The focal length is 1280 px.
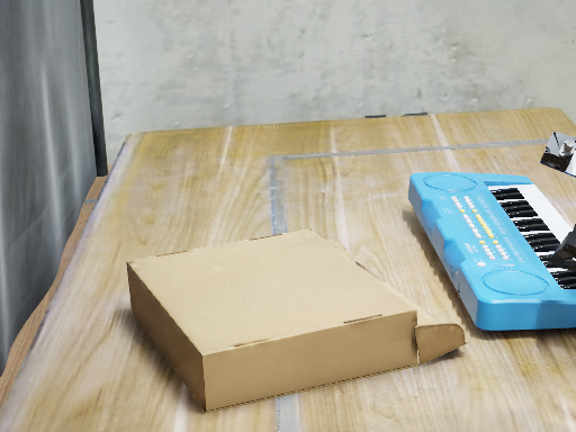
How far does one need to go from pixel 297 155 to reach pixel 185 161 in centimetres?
17.6

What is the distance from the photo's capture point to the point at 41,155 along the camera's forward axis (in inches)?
64.23

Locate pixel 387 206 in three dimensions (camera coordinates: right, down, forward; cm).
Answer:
(13.4, -1.3, 172.7)

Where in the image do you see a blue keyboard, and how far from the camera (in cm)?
(460,213), 152.6 cm

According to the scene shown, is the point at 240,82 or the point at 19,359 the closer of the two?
the point at 19,359

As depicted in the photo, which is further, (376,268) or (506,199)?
(506,199)

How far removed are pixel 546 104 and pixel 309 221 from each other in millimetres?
692

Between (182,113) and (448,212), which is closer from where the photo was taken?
(448,212)

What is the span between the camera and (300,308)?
4.066 feet

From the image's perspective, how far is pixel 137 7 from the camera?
2.163 m

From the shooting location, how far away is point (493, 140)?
2.017 metres

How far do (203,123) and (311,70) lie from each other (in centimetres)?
20.8

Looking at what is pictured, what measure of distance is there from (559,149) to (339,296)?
26.0cm

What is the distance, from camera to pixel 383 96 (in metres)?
2.204

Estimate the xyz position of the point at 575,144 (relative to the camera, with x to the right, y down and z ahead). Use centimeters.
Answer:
(26.1, -6.5, 116.7)

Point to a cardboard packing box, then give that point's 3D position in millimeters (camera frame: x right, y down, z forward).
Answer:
(258,288), at (-30, 73, 1298)

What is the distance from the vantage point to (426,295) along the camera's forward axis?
1416 millimetres

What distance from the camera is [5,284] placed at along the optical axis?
145.5 cm

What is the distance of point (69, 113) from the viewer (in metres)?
1.906
